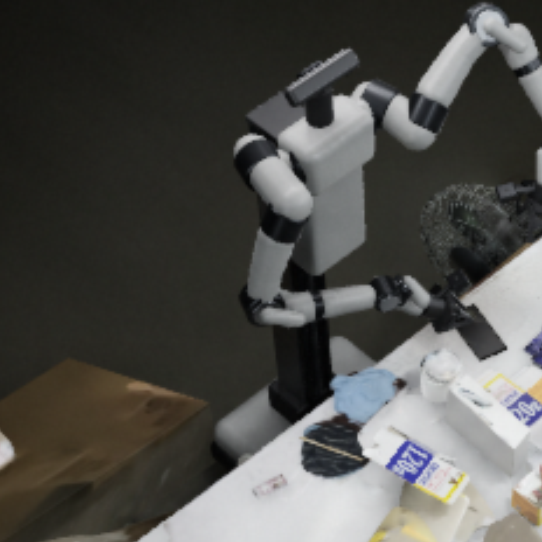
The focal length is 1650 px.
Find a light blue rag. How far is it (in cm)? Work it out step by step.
Pixel: (356, 395)
Edge pixels: (334, 403), (394, 387)
Size in the image = sqrt((394 - 334)^2 + (403 - 387)^2) = 62 px
True size ≈ 14.0 cm
Distance = focal length * true size / size in the image = 1650 * 14.0 / 62 = 372.6 cm
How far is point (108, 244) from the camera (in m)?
5.00
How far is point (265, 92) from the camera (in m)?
5.38
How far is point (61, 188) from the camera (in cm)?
513.7
